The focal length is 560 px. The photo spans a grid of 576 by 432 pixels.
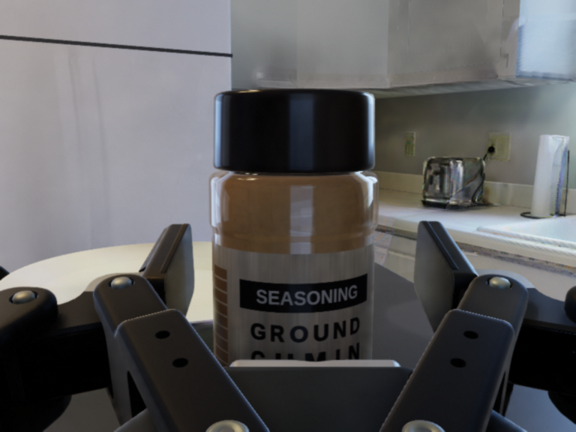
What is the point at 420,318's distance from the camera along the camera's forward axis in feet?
0.935

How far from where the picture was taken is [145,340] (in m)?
0.093

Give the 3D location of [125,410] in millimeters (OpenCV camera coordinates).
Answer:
(-30, 36, 105)

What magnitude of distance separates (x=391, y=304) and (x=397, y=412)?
23.7 cm

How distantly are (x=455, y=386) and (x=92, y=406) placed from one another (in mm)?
149

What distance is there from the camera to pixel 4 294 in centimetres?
11.5

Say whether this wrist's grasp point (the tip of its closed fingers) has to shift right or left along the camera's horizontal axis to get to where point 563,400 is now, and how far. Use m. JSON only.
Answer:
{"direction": "right", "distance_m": 0.053}

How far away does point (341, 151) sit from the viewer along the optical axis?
0.131 meters

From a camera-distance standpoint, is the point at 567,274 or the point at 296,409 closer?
the point at 296,409

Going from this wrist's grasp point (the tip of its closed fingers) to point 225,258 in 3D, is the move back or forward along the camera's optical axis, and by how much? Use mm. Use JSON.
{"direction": "back", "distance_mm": 34}

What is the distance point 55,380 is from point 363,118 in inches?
3.50

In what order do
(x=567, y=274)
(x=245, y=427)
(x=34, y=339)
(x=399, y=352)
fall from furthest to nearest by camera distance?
(x=567, y=274) > (x=399, y=352) > (x=34, y=339) > (x=245, y=427)

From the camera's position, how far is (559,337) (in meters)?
0.113

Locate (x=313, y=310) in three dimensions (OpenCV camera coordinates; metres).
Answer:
(0.006, 0.022, 0.133)

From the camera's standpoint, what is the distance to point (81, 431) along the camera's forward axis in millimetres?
176

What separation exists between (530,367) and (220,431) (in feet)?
0.243

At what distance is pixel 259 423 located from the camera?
74 millimetres

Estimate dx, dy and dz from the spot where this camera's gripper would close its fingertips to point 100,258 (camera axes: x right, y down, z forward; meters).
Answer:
(-0.125, 0.018, 0.187)

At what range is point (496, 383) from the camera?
84 millimetres

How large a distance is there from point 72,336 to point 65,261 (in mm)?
248

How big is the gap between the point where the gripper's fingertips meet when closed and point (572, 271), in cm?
139.7

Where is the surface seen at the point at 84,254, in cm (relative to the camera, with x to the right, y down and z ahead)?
(-12.9, 2.4, 35.7)

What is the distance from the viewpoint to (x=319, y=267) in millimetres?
132

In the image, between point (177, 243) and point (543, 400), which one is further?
point (543, 400)

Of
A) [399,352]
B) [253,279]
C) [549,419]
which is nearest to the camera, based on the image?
[253,279]

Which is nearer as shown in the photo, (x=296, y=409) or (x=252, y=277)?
(x=296, y=409)

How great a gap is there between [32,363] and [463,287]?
0.305 ft
